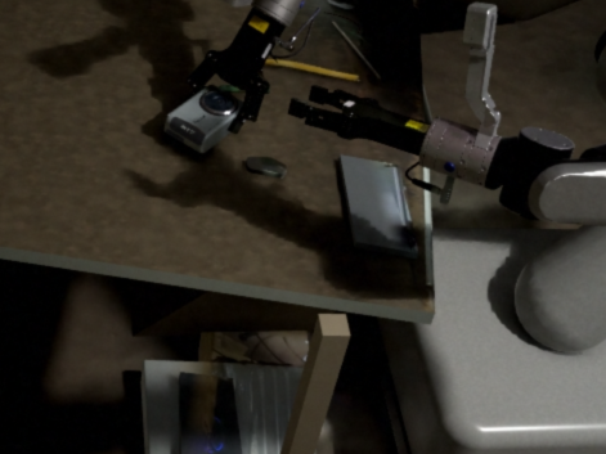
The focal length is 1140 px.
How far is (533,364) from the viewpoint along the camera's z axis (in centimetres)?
191.4

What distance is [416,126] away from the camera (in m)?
1.233

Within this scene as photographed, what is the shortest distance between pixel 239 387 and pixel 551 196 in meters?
1.011

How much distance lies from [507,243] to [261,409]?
54.1 centimetres

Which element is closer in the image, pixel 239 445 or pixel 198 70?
pixel 198 70

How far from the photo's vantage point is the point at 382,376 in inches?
82.83

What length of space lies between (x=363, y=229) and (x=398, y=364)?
2.310 ft

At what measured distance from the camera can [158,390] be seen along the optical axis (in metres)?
2.007

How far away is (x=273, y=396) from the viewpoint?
6.697ft

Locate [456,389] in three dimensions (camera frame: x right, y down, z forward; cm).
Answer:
(24.4, 25.8, 184.9)

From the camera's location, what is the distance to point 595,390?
6.226ft

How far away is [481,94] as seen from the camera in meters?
1.188

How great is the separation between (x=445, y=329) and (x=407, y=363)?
99 millimetres

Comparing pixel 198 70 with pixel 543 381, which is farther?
pixel 543 381

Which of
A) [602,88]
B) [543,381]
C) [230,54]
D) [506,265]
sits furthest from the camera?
[506,265]

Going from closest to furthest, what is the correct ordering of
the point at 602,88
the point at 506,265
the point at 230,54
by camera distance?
the point at 230,54 < the point at 602,88 < the point at 506,265

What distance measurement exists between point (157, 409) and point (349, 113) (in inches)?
36.34

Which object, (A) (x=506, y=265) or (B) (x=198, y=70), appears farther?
(A) (x=506, y=265)

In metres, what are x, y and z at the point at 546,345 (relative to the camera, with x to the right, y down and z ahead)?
(0.406, 0.197, 1.941)

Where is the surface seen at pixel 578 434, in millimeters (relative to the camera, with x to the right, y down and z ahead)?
(434, 327, 1841)

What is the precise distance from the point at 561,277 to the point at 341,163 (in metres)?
0.581

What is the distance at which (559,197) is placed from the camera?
45.46 inches

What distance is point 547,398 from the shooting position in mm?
1868
